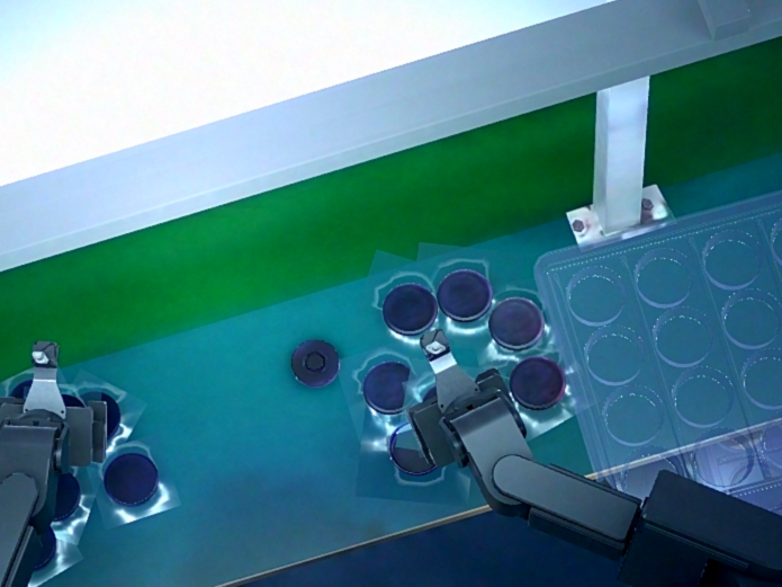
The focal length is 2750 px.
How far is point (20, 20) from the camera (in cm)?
279.9
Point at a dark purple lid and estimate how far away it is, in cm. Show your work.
Position in the image: (473, 281)
Edges: (460, 348), (471, 248)
Size in the image = sqrt((471 - 460)^2 + (348 - 248)^2) = 101 px
Real size: about 12.1 cm
Distance = focal length * real size / size in the image = 2750 * 12.1 / 101 = 329.5 cm
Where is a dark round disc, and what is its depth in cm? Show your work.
Position in the image: (137, 462)
Edges: (94, 493), (169, 468)
Size in the image = sqrt((169 - 94)^2 + (493 - 468)^2) = 79 px
Real size: about 8.9 cm
Distance = focal length * real size / size in the image = 2750 * 8.9 / 79 = 309.8 cm
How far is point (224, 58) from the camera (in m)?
2.760
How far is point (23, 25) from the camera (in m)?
2.797
